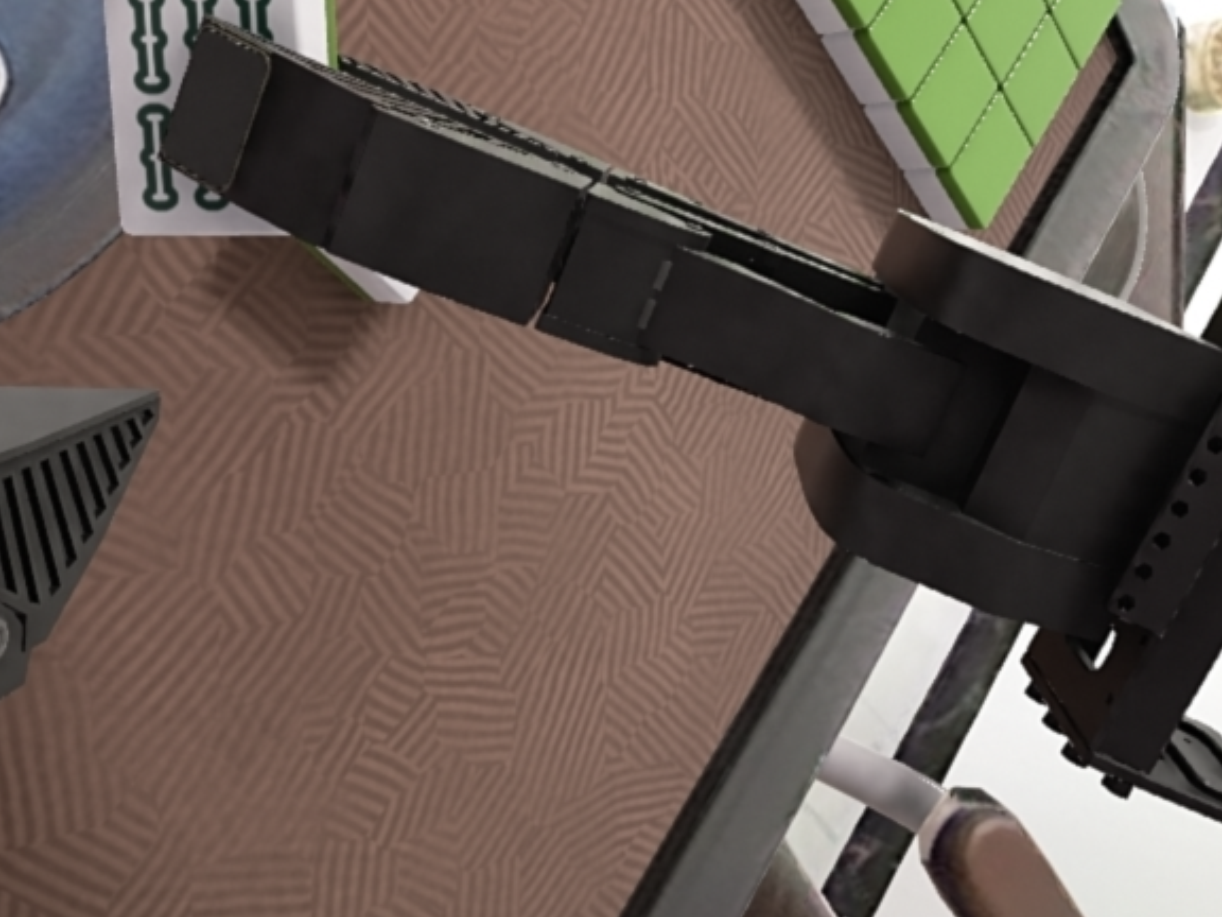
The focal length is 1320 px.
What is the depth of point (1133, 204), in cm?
112.3
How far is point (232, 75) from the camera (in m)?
0.223
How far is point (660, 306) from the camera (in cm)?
22.0
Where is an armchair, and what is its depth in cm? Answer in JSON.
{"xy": [1036, 907], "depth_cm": 78.7}
